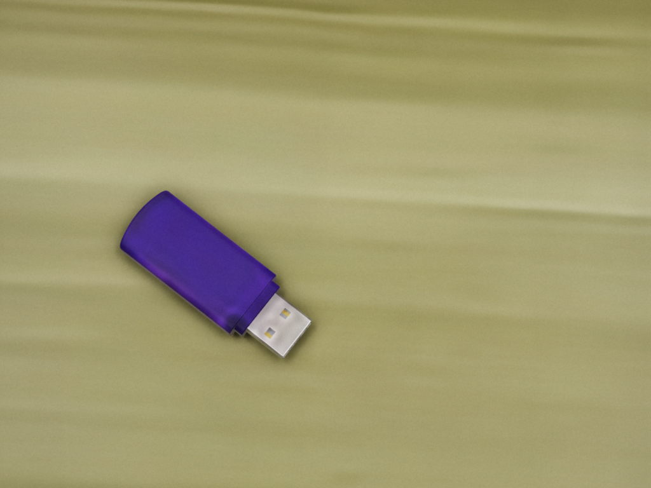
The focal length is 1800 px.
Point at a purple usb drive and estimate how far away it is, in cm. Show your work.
Pixel: (242, 283)
Opposite edges: (136, 214), (298, 340)
Apparent size = √((298 - 136)² + (340 - 214)²) = 205 px
Physical size ≈ 5.1 cm
Distance from the camera = focal length × physical size / apparent size = 1800 × 5.1 / 205 = 44.8 cm
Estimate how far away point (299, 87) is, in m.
0.461
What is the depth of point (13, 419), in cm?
44.4
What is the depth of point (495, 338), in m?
0.449
